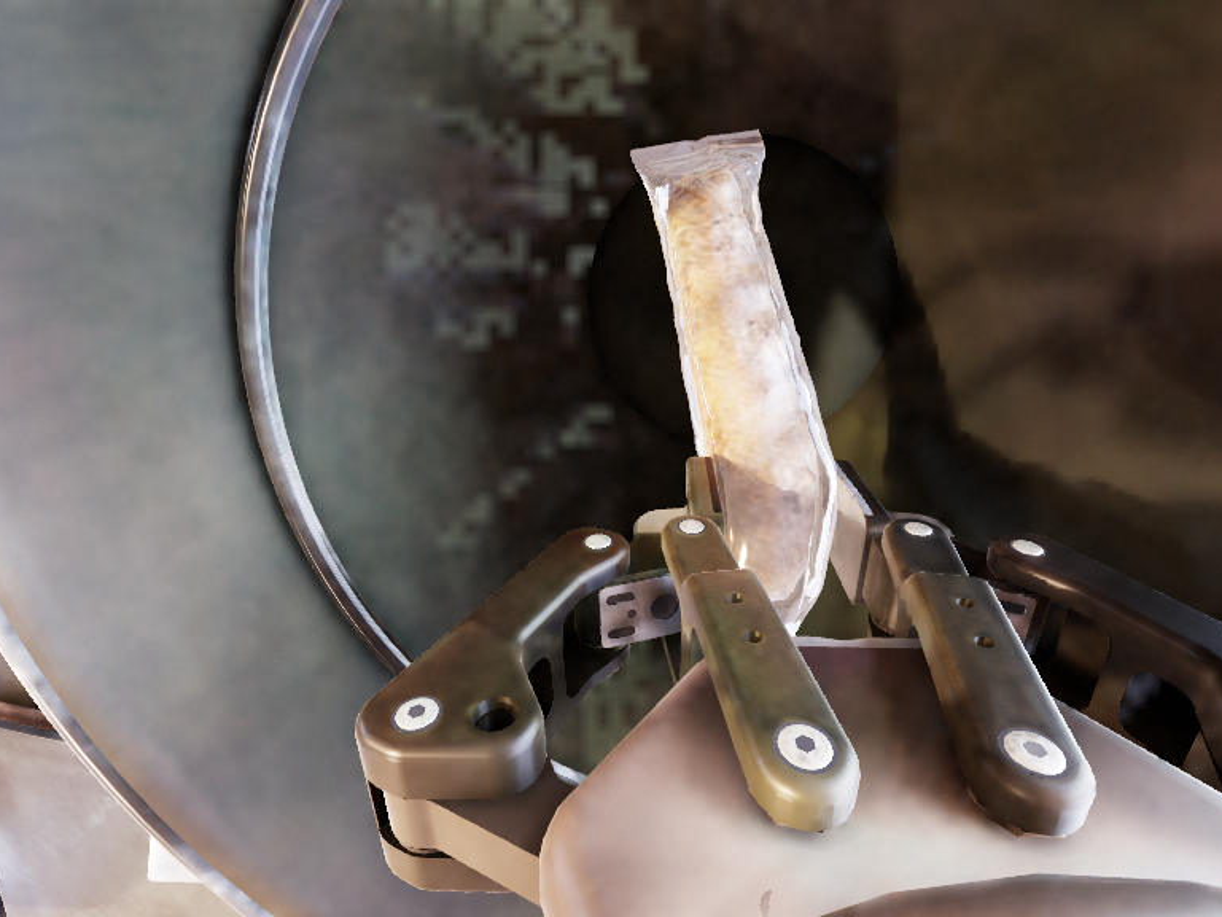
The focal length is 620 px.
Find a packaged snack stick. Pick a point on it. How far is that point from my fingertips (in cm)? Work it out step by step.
Where the fingertips would meet: at (764, 488), depth ~ 16.9 cm
Packaged snack stick: at (783, 529), depth ~ 15.0 cm
Forward = object depth - fingertip depth = 15.0 - 16.9 = -1.9 cm
Right of the fingertips ~ 0.1 cm
Down from the fingertips ~ 0.9 cm
Straight-line distance = sqrt(forward**2 + right**2 + down**2) = sqrt((-1.9)**2 + 0.1**2 + 0.9**2) = 2.1 cm
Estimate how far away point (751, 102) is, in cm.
26.4
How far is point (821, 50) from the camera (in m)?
0.213
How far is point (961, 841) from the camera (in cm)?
6.6
